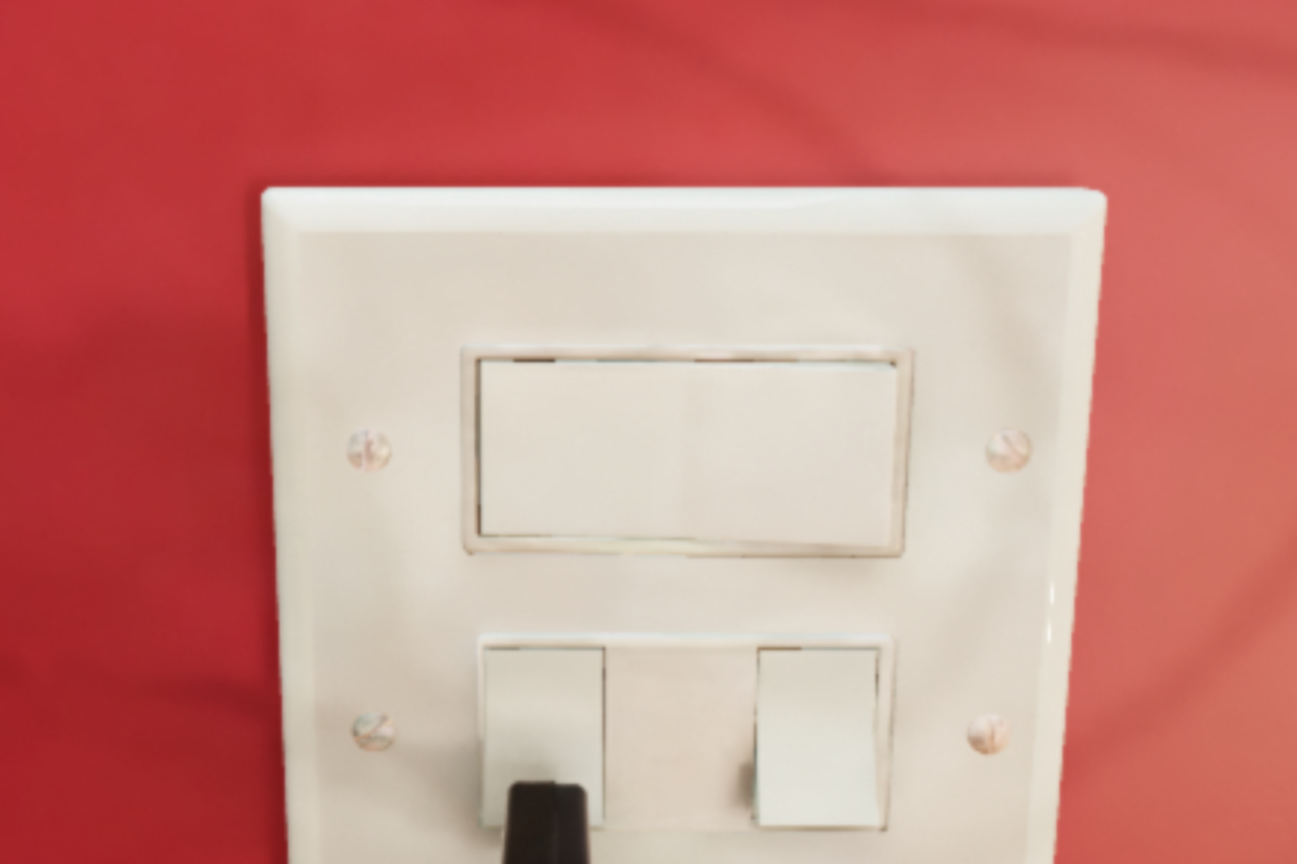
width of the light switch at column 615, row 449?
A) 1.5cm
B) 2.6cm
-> B
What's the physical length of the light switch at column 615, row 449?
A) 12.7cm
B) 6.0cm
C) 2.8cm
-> B
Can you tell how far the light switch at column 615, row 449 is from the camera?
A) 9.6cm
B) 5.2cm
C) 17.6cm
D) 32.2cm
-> C
